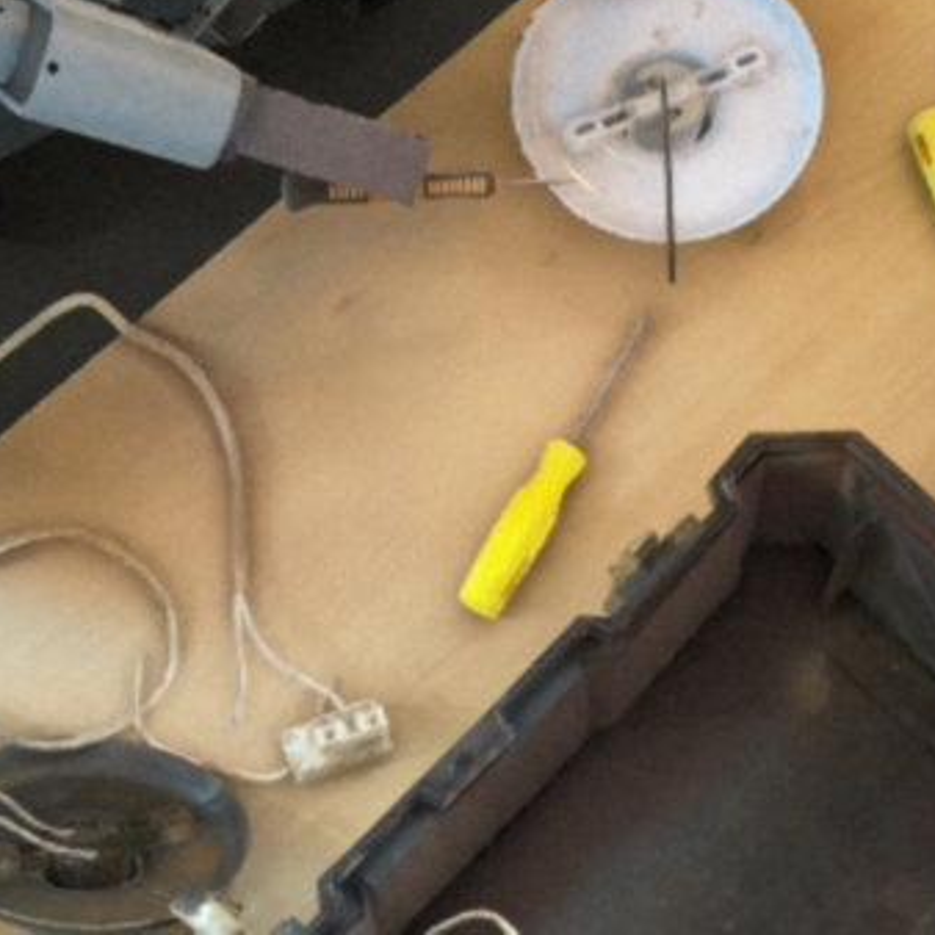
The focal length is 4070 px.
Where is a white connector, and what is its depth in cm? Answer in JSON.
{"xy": [330, 745], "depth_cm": 178.0}
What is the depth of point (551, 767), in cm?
179.3
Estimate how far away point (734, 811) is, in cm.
181.1
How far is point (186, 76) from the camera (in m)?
1.68
